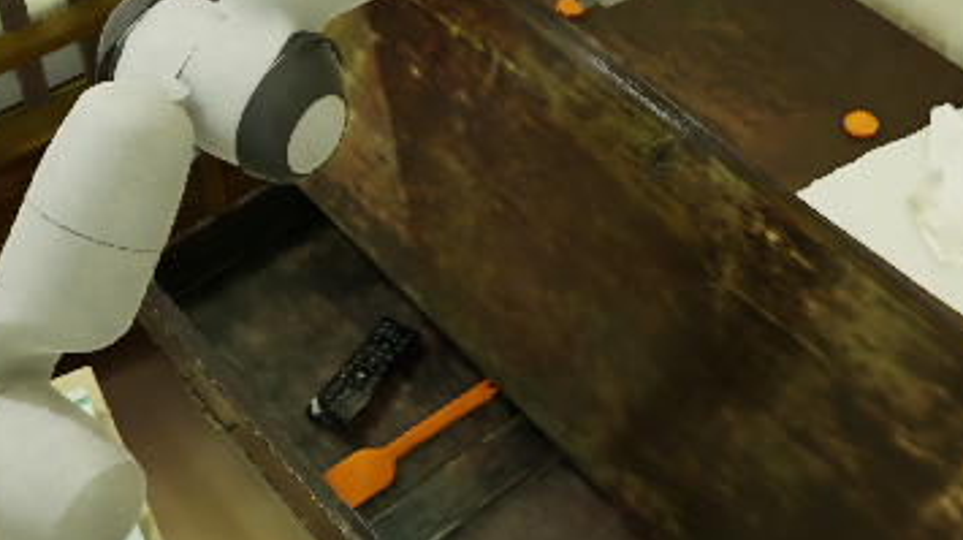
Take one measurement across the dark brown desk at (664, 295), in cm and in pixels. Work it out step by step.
Physical size ≈ 33.9 cm
Endpoints: (553, 441), (756, 177)
Apparent size = sqrt((756 - 553)^2 + (441 - 177)^2) = 333 px
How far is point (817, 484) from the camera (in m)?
1.445
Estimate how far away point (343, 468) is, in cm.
173.5
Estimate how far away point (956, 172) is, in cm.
152.8
